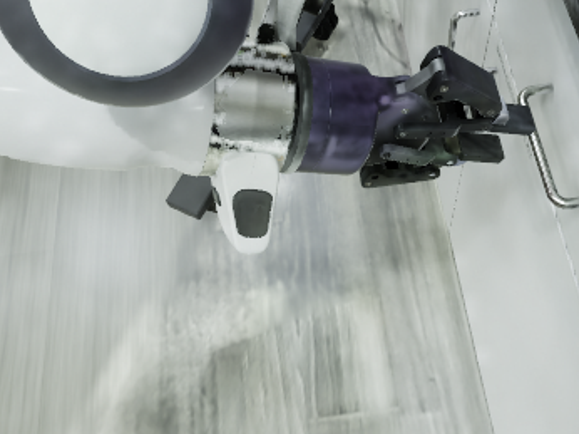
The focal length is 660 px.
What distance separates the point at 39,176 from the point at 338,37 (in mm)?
682

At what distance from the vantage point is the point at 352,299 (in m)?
1.176

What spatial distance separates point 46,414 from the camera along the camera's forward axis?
3.835ft

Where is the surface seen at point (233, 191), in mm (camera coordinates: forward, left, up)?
(392, 32, 16)

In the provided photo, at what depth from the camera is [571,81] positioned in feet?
1.496

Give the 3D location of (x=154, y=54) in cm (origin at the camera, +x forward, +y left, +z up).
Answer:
(25.2, 5.0, 6.2)

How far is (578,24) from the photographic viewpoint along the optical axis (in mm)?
404

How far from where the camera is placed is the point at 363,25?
1429 millimetres

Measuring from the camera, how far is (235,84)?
36.6cm

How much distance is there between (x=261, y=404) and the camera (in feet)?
3.686

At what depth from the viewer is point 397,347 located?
1.129m

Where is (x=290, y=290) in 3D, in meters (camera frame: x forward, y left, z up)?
(1.198, -0.005, -0.128)

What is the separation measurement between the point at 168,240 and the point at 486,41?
0.772 m

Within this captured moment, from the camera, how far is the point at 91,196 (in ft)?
4.383
